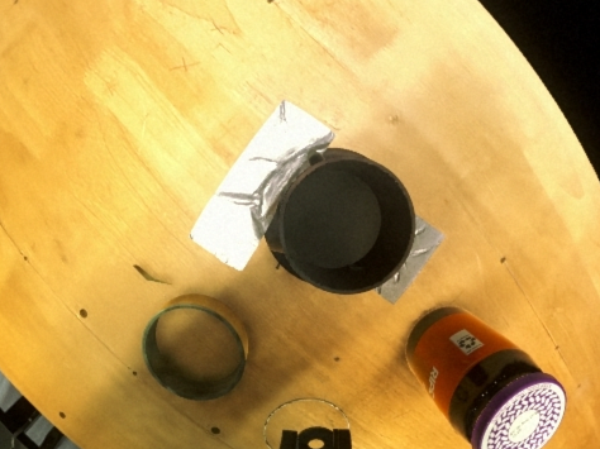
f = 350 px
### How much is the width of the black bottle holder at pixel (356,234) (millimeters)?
81 millimeters

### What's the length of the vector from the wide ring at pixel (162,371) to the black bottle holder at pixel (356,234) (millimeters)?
190 millimeters

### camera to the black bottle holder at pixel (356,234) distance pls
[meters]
0.263 meters

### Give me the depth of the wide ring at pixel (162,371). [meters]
0.259 meters

